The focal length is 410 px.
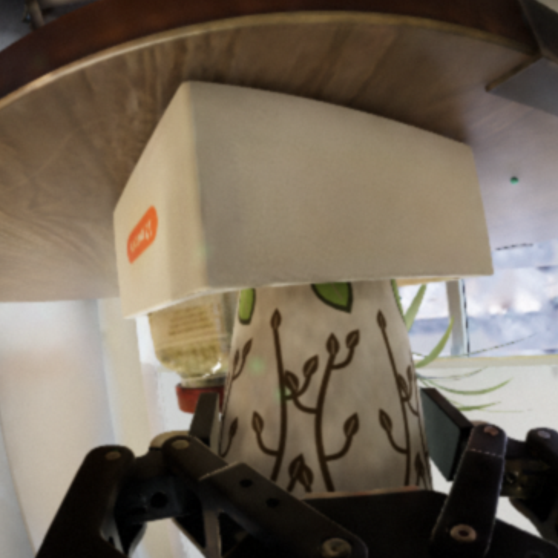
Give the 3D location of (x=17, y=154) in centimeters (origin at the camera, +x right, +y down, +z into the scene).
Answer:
(-9.0, -4.8, 12.3)

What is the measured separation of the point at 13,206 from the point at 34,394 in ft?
5.691

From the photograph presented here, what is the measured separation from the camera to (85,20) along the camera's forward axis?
0.292ft

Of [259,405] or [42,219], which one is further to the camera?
[42,219]

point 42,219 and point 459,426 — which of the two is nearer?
point 459,426

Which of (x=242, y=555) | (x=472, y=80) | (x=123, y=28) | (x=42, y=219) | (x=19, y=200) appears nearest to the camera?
(x=242, y=555)

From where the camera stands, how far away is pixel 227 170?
107 millimetres

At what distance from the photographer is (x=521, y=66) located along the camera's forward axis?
0.332 ft

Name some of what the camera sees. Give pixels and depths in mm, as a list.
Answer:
- wooden box [192,189]: 102 mm

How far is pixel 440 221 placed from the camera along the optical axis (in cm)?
14.9

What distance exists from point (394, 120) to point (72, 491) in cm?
15.9

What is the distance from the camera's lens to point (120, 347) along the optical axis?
175.9 centimetres

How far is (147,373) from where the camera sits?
1680 mm

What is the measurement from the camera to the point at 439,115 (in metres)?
0.143

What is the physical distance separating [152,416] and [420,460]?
5.677 feet

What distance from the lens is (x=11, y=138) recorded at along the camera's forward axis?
11.1 centimetres

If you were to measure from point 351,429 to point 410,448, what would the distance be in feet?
0.072

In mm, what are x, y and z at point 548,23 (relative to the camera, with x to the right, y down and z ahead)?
(85, -86, 98)
